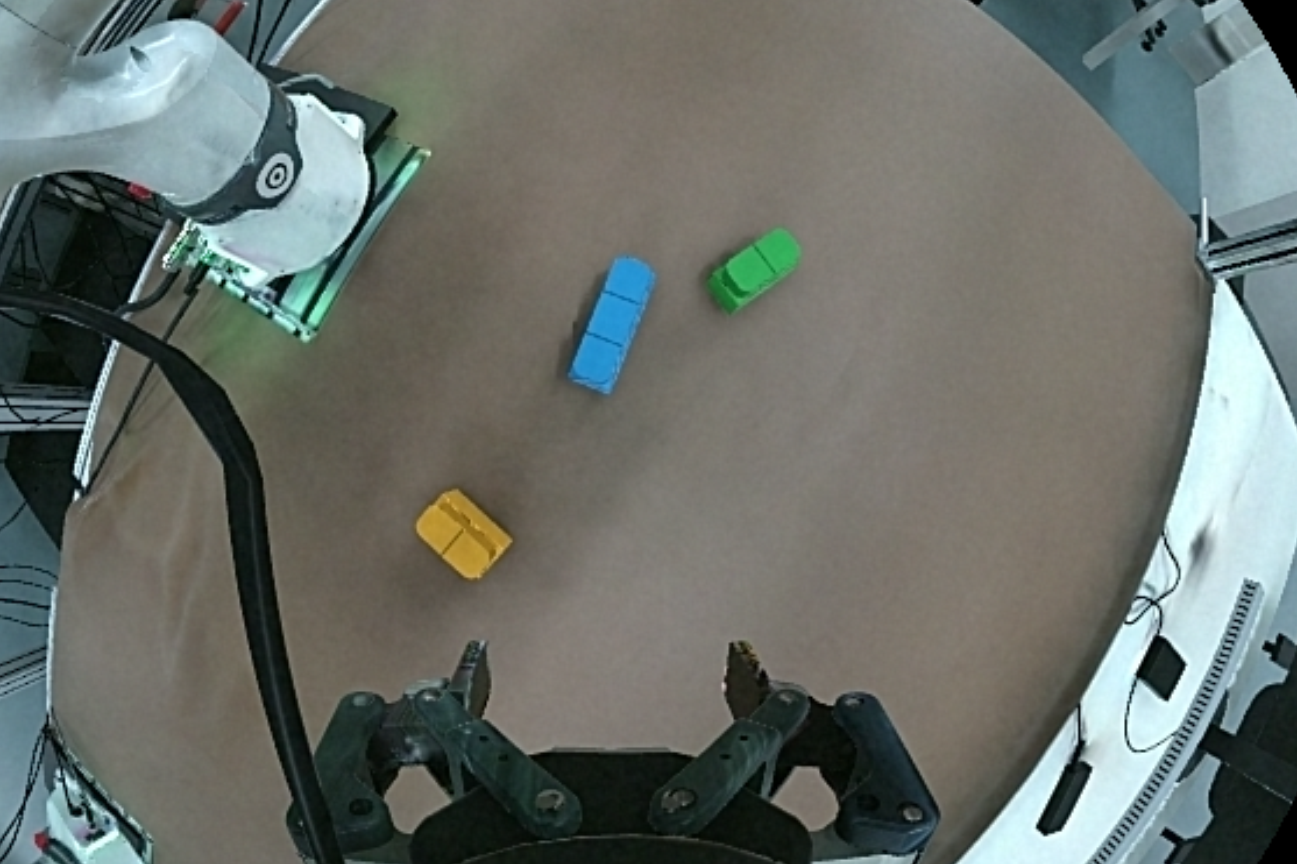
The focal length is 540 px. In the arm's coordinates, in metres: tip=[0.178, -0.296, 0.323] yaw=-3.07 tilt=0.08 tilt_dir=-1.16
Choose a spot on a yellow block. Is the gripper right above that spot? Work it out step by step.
Yellow block: at (457, 520)
Going straight down, the gripper lands at: (610, 533)
Error right in the picture ≈ -0.109 m
Error up in the picture ≈ 0.017 m
Picture right, in the arm's axes = (cos(yaw), sin(yaw)) = (cos(-3.07), sin(-3.07)) = (-0.997, -0.072)
Picture up, in the arm's axes = (-sin(yaw), cos(yaw)) = (0.072, -0.997)
Move = error right × picture right + error up × picture up = -0.109 × (-0.997, -0.072) + 0.017 × (0.072, -0.997) = (0.110, -0.009) m
Target = tip + move = (0.178, -0.296) + (0.110, -0.009) = (0.288, -0.305) m
Distance to move = √(0.110² + (-0.009)²) = 0.110 m
Lined up (within 0.02 m)? 0.110 ≥ 0.02, so no
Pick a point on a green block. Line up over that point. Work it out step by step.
Green block: at (743, 285)
Going straight down, the gripper lands at: (610, 533)
Error right in the picture ≈ 0.094 m
Error up in the picture ≈ 0.185 m
Picture right, in the arm's axes = (cos(yaw), sin(yaw)) = (cos(-3.07), sin(-3.07)) = (-0.997, -0.072)
Picture up, in the arm's axes = (-sin(yaw), cos(yaw)) = (0.072, -0.997)
Move = error right × picture right + error up × picture up = 0.094 × (-0.997, -0.072) + 0.185 × (0.072, -0.997) = (-0.080, -0.191) m
Target = tip + move = (0.178, -0.296) + (-0.080, -0.191) = (0.098, -0.487) m
Distance to move = √((-0.080)² + (-0.191)²) = 0.207 m
Lined up before moving (within 0.02 m)? 0.207 ≥ 0.02, so no
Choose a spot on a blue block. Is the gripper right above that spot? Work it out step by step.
Blue block: at (599, 355)
Going straight down, the gripper lands at: (610, 533)
Error right in the picture ≈ -0.008 m
Error up in the picture ≈ 0.133 m
Picture right, in the arm's axes = (cos(yaw), sin(yaw)) = (cos(-3.07), sin(-3.07)) = (-0.997, -0.072)
Picture up, in the arm's axes = (-sin(yaw), cos(yaw)) = (0.072, -0.997)
Move = error right × picture right + error up × picture up = -0.008 × (-0.997, -0.072) + 0.133 × (0.072, -0.997) = (0.018, -0.132) m
Target = tip + move = (0.178, -0.296) + (0.018, -0.132) = (0.196, -0.428) m
Distance to move = √(0.018² + (-0.132)²) = 0.133 m
Lined up (within 0.02 m)? 0.133 ≥ 0.02, so no
